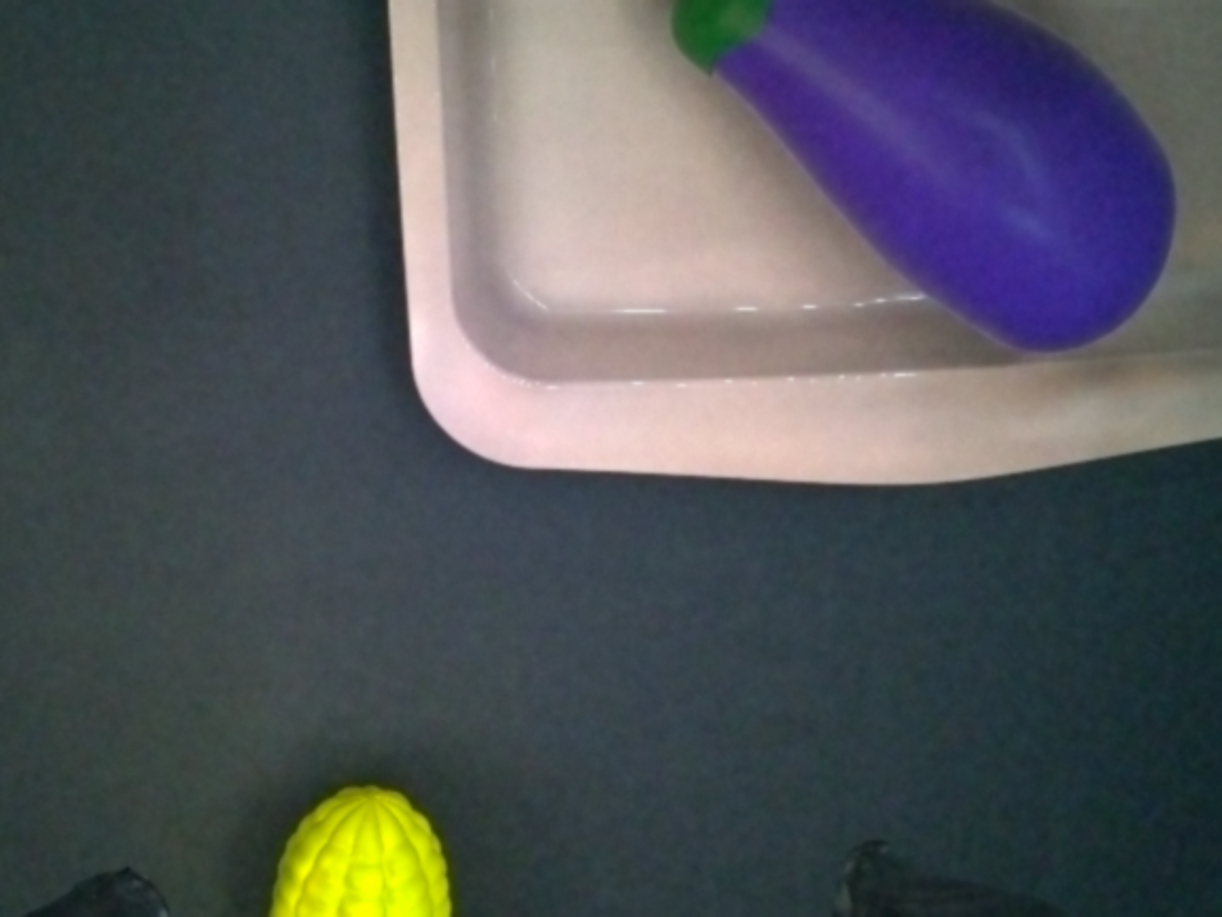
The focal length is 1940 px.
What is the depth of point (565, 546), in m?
0.294
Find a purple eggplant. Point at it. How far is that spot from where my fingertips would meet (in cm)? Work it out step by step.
Where the fingertips would meet: pixel (503, 905), depth ~ 14.9 cm
Purple eggplant: pixel (1046, 255), depth ~ 23.8 cm
Forward = object depth - fingertip depth = 23.8 - 14.9 = 8.9 cm
Right of the fingertips ~ 7.1 cm
Down from the fingertips ~ -5.9 cm
Straight-line distance = sqrt(forward**2 + right**2 + down**2) = sqrt(8.9**2 + 7.1**2 + (-5.9)**2) = 12.8 cm
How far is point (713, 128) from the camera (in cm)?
26.7
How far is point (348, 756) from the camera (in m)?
0.306
